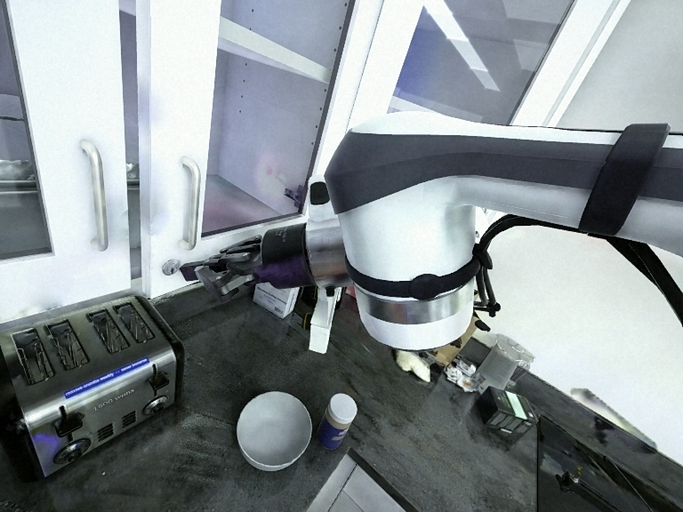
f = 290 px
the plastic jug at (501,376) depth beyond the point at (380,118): 837 millimetres
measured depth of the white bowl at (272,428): 713 millimetres
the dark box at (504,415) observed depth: 882 millimetres
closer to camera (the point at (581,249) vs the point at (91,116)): the point at (91,116)
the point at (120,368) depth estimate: 547 millimetres
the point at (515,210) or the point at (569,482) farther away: the point at (569,482)
